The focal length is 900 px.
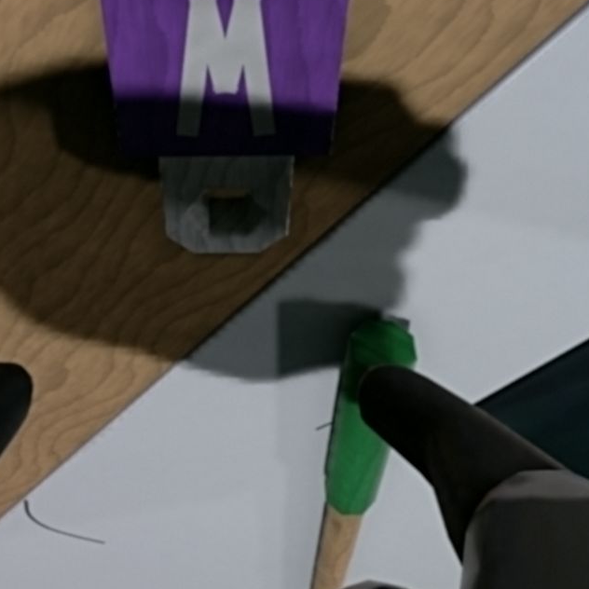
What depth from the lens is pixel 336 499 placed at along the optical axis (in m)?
0.266

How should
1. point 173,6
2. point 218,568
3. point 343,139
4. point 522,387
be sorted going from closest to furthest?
1. point 173,6
2. point 343,139
3. point 522,387
4. point 218,568

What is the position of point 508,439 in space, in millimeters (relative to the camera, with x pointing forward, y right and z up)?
(112, 26, -17)

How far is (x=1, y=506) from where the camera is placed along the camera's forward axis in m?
0.292

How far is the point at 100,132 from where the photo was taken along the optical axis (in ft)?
0.529

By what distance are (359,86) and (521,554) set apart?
9.2cm

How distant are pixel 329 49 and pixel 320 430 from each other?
0.150 meters

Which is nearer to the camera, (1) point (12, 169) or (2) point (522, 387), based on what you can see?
(1) point (12, 169)

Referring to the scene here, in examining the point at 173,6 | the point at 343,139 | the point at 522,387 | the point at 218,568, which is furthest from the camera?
the point at 218,568

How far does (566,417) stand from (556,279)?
68 mm

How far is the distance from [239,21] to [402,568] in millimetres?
275

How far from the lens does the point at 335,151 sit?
0.169 metres

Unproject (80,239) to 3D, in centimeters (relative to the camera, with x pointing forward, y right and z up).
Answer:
(18.5, -4.5, 1.2)

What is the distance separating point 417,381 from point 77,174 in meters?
0.079

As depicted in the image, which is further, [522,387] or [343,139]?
[522,387]

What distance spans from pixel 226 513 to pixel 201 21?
0.213 metres

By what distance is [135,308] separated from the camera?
20.6cm

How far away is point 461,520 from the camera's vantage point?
104mm

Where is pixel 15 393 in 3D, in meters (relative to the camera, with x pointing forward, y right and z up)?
(0.128, -0.040, -0.014)

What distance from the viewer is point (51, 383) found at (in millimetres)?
231

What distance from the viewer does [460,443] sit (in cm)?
11.2

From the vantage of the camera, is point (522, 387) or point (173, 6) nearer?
point (173, 6)

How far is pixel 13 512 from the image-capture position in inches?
11.71
